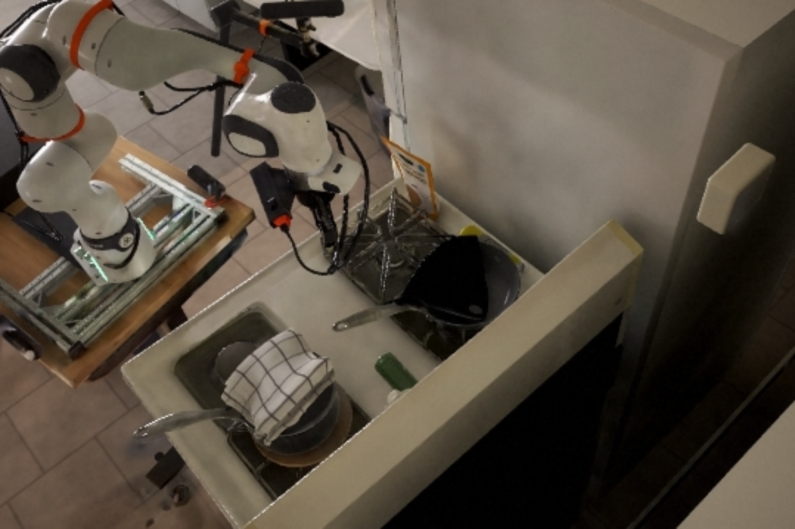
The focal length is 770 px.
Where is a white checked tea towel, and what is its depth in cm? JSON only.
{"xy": [255, 386], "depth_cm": 128.2}
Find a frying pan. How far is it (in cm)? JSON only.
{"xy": [505, 276], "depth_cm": 152.2}
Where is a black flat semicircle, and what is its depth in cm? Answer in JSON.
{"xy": [455, 288], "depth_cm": 151.3}
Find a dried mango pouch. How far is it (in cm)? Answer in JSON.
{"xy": [413, 177], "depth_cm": 161.4}
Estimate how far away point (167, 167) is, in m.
2.139
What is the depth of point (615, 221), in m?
1.287
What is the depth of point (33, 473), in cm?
241.3
